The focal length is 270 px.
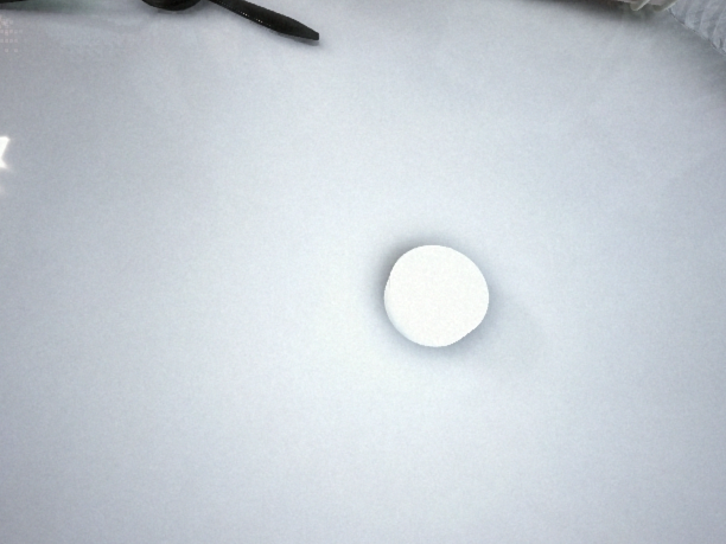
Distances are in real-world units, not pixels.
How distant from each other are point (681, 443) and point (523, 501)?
0.047 m

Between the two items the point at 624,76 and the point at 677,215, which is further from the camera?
the point at 624,76

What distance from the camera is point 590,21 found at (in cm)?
17.3

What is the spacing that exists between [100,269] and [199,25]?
0.518ft

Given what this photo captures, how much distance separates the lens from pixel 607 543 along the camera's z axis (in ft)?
0.209

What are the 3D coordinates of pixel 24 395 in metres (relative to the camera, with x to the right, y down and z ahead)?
(-0.090, 0.033, 0.073)

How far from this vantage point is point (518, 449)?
0.071 m

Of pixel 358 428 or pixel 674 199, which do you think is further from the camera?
pixel 674 199

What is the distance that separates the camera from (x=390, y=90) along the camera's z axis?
0.136 m

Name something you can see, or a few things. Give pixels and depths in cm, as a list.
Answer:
- small white disc [432,290]: 7.7 cm
- black plastic fork [186,0]: 16.1 cm

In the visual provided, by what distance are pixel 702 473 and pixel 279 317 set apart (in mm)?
119

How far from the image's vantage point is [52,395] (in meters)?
0.073

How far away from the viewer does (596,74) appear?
0.147 meters

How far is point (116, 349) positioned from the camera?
0.258 ft

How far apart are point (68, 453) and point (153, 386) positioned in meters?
0.022

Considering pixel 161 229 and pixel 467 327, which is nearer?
pixel 467 327

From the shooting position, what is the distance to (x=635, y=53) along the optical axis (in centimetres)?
15.8

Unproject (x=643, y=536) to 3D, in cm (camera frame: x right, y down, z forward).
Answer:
(6.5, 6.2, 6.4)
